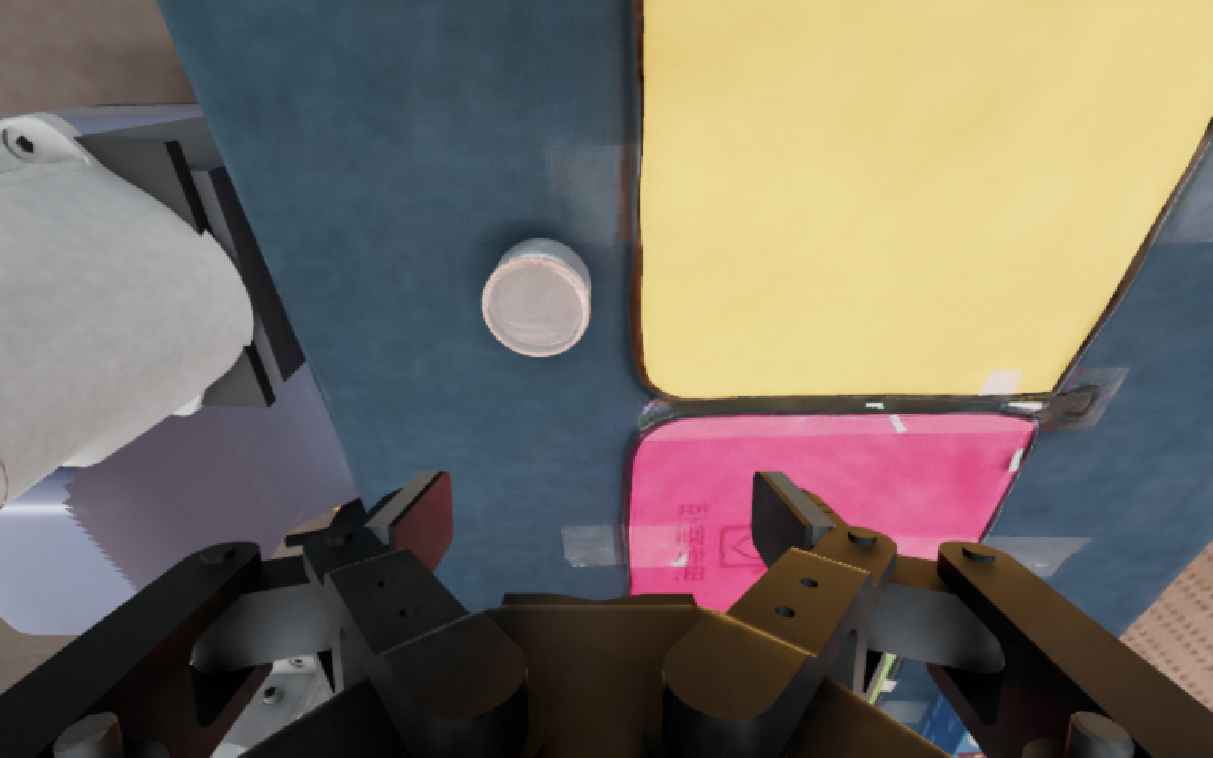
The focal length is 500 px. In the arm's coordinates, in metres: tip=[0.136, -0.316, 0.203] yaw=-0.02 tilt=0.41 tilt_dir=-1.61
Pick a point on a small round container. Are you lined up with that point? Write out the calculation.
Small round container: at (559, 253)
Going straight down, the gripper lands at: (607, 269)
Error right in the image ≈ -0.026 m
Error up in the image ≈ 0.016 m
Image right, in the arm's axes = (cos(yaw), sin(yaw)) = (cos(-0.02), sin(-0.02)) = (1.000, -0.020)
Image up, in the arm's axes = (-sin(yaw), cos(yaw)) = (0.020, 1.000)
Move = error right × image right + error up × image up = -0.026 × (1.000, -0.020) + 0.016 × (0.020, 1.000) = (-0.026, 0.017) m
Goal = tip + move = (0.136, -0.316) + (-0.026, 0.017) = (0.110, -0.299) m
Distance to move = √((-0.026)² + 0.017²) = 0.031 m
Lined up (within 0.02 m)? 0.031 ≥ 0.02, so no
